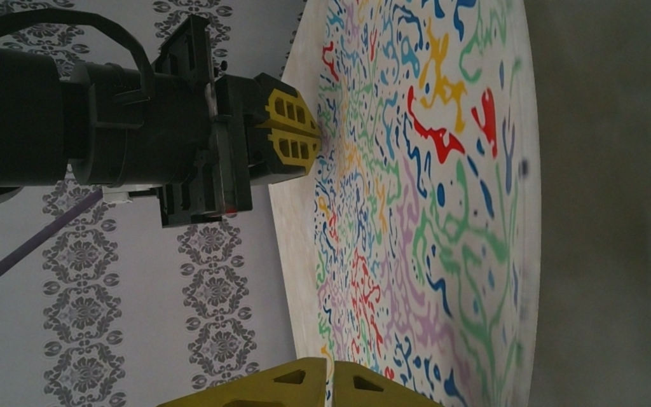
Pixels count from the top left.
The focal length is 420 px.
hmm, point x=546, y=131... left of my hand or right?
right
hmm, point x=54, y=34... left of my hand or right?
left
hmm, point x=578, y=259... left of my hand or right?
right
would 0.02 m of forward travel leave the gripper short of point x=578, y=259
Yep.
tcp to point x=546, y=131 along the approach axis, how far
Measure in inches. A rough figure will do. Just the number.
2
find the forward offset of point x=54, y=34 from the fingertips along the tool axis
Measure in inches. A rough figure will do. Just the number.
13
